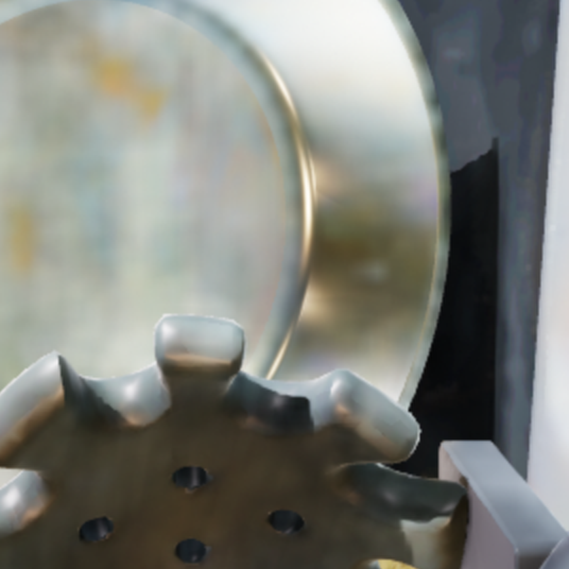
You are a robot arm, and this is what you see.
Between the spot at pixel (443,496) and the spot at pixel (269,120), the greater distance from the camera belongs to the spot at pixel (269,120).
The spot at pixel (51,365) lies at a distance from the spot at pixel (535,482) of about 35.9 cm.
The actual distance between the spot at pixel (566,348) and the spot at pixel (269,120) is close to 14.3 cm.
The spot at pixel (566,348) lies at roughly 44.1 cm from the camera.
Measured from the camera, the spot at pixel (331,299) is 48.5 cm away.
